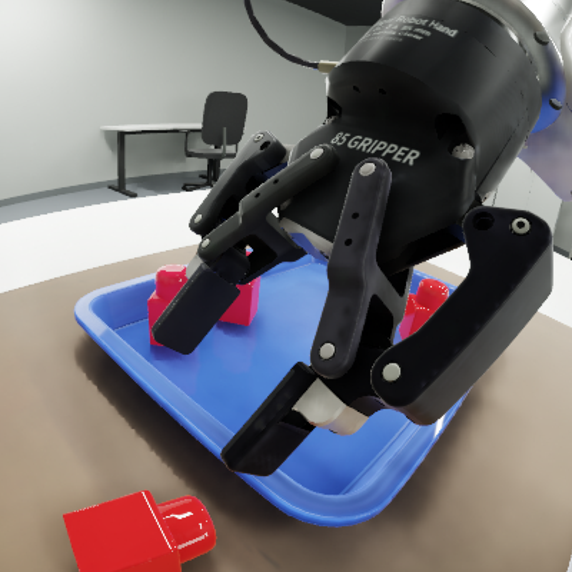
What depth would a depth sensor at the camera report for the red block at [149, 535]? 4.5 inches
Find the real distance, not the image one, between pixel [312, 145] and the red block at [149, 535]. 6.4 inches
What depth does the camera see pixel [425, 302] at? 12.2 inches
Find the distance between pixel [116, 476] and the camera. 6.7 inches
